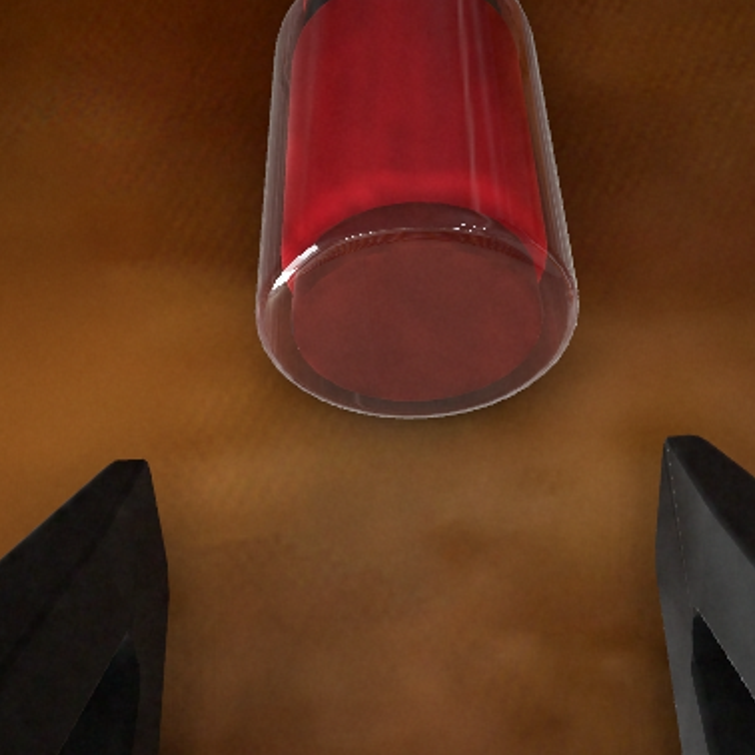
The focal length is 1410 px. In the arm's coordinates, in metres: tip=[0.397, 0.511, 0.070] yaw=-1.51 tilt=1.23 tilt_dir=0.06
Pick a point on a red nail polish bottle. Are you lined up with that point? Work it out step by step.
Red nail polish bottle: at (378, 144)
Going straight down, the gripper lands at: (414, 588)
Error right in the image ≈ -0.001 m
Error up in the image ≈ 0.028 m
Image right, in the arm's axes = (cos(yaw), sin(yaw)) = (cos(-1.51), sin(-1.51)) = (0.061, -0.998)
Image up, in the arm's axes = (-sin(yaw), cos(yaw)) = (0.998, 0.061)
Move = error right × image right + error up × image up = -0.001 × (0.061, -0.998) + 0.028 × (0.998, 0.061) = (0.028, 0.003) m
Target = tip + move = (0.397, 0.511) + (0.028, 0.003) = (0.425, 0.514) m
Length of the move = √(0.028² + 0.003²) = 0.028 m
Lined up (within 0.02 m)? 0.028 ≥ 0.02, so no
